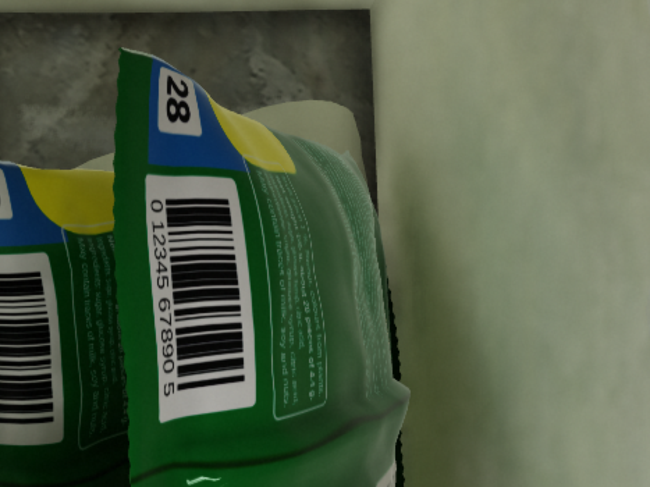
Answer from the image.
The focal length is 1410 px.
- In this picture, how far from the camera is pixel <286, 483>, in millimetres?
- 218 millimetres
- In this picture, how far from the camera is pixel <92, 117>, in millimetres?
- 376 millimetres
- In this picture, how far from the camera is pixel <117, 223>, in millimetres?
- 192 millimetres
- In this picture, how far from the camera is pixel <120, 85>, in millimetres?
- 195 millimetres
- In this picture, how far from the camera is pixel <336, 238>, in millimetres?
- 247 millimetres
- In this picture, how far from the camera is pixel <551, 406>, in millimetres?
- 232 millimetres
